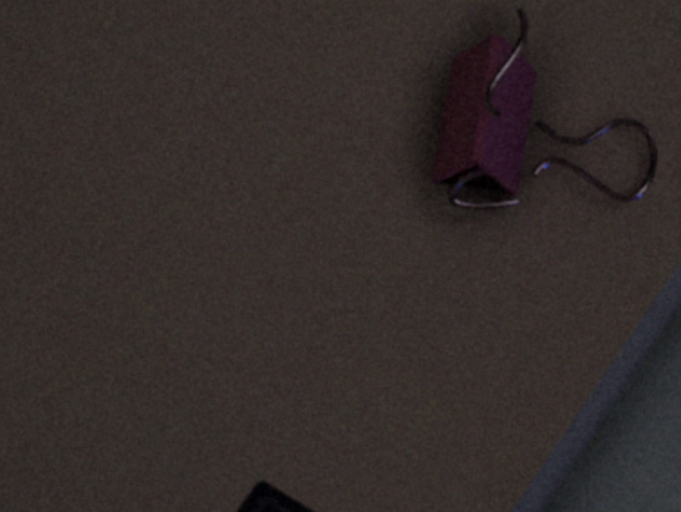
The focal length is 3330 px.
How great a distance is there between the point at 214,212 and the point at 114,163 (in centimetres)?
1.3

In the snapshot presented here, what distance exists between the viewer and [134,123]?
0.37m

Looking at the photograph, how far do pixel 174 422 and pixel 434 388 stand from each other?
28mm

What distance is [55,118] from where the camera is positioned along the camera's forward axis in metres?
0.37

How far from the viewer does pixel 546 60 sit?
36.9 cm

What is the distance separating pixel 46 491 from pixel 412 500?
0.04 m

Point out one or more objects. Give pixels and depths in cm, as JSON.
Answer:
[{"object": "small pink binder clip", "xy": [466, 142], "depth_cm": 35.8}]

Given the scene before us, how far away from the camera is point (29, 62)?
0.37 meters

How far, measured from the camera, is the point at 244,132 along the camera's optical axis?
0.37 meters

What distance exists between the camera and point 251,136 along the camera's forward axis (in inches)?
14.44

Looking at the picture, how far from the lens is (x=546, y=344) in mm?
356

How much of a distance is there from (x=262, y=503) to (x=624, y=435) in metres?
0.05

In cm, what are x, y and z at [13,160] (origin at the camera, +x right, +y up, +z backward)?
(-3.6, 1.1, -36.7)

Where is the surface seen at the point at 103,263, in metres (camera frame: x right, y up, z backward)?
(-0.026, -0.001, -0.361)

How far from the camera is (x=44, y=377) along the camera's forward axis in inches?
14.02
